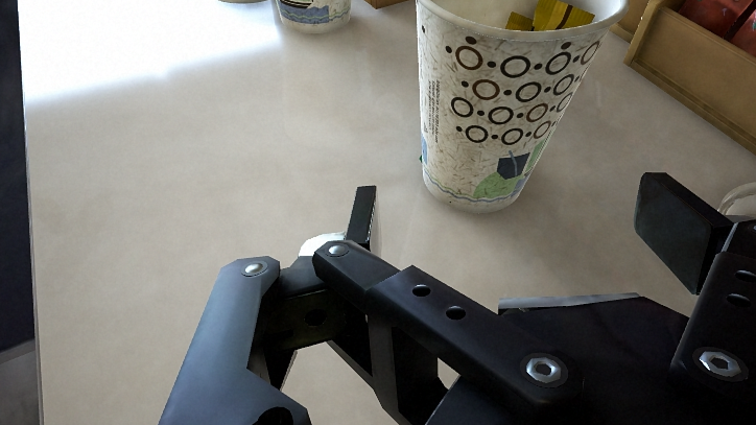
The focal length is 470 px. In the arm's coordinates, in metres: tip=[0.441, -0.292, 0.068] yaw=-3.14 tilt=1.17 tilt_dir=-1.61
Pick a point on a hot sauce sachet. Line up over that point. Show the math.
Hot sauce sachet: at (704, 5)
Where the gripper would land: (469, 293)
Error right in the image ≈ 0.178 m
Error up in the image ≈ 0.193 m
Image right, in the arm's axes = (cos(yaw), sin(yaw)) = (cos(-3.14), sin(-3.14)) = (-1.000, -0.002)
Image up, in the arm's axes = (-sin(yaw), cos(yaw)) = (0.002, -1.000)
Move = error right × image right + error up × image up = 0.178 × (-1.000, -0.002) + 0.193 × (0.002, -1.000) = (-0.178, -0.193) m
Target = tip + move = (0.441, -0.292) + (-0.178, -0.193) = (0.263, -0.485) m
Length of the move = √((-0.178)² + (-0.193)²) = 0.263 m
Already lined up (within 0.02 m)? 0.263 ≥ 0.02, so no
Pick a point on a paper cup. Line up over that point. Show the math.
Paper cup: at (479, 159)
Where the gripper would land: (469, 293)
Error right in the image ≈ 0.004 m
Error up in the image ≈ 0.045 m
Image right, in the arm's axes = (cos(yaw), sin(yaw)) = (cos(-3.14), sin(-3.14)) = (-1.000, -0.002)
Image up, in the arm's axes = (-sin(yaw), cos(yaw)) = (0.002, -1.000)
Move = error right × image right + error up × image up = 0.004 × (-1.000, -0.002) + 0.045 × (0.002, -1.000) = (-0.004, -0.045) m
Target = tip + move = (0.441, -0.292) + (-0.004, -0.045) = (0.437, -0.337) m
Length of the move = √((-0.004)² + (-0.045)²) = 0.045 m
Already lined up (within 0.02 m)? 0.045 ≥ 0.02, so no
